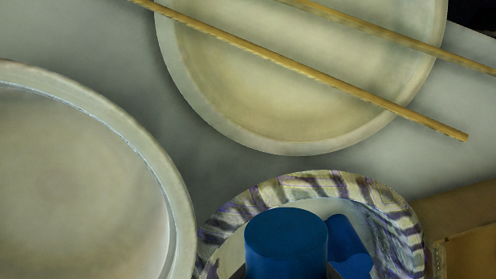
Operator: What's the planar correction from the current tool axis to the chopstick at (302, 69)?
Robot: Shift 6 mm to the right and 93 mm up.
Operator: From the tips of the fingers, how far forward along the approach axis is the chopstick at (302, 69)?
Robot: 30 mm more.
